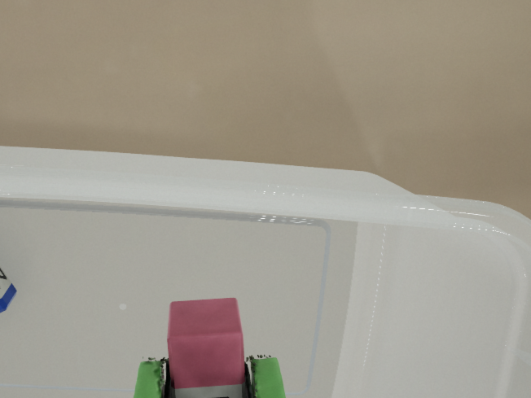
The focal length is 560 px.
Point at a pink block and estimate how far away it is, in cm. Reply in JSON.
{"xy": [204, 397], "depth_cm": 14.3}
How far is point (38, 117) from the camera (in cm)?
27.8
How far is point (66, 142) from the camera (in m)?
0.28
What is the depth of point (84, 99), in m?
0.28
